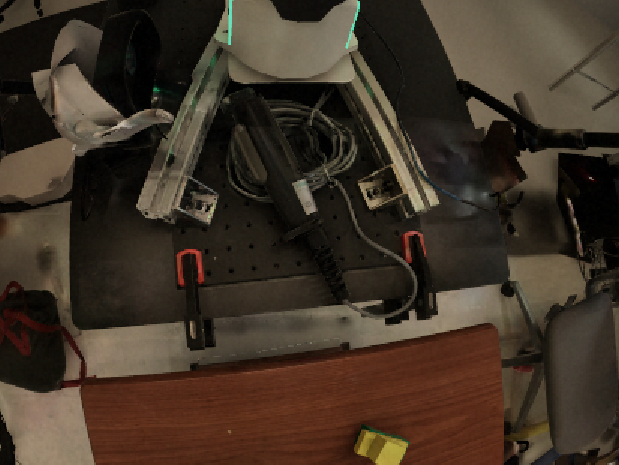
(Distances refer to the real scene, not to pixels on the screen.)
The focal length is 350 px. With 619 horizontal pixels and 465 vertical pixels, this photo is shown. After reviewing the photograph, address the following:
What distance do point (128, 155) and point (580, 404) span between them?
1.19m

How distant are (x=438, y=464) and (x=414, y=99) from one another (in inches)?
21.39

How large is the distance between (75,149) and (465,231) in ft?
1.63

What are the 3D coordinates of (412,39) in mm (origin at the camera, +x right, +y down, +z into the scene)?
(186, -352, 543)

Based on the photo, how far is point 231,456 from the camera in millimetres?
346

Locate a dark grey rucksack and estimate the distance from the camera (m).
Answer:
(2, 341), 0.711 m

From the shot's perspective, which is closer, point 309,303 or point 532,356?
point 309,303

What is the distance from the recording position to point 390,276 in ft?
1.37

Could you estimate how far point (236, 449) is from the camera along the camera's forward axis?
1.147ft

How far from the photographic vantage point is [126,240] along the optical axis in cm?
36.9

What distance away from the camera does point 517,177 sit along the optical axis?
2.061 feet

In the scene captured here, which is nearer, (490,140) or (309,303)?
(309,303)

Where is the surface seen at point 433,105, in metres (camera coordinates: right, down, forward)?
(0.197, -0.206, 0.506)

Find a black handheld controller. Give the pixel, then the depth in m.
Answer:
(267, 171), 0.361 m

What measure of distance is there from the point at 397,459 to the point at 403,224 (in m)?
0.28

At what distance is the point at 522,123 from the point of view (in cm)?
42.8

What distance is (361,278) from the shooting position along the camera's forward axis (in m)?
0.41

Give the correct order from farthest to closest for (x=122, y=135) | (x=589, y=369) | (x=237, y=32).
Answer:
1. (x=589, y=369)
2. (x=237, y=32)
3. (x=122, y=135)

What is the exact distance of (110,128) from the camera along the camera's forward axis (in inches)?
10.57
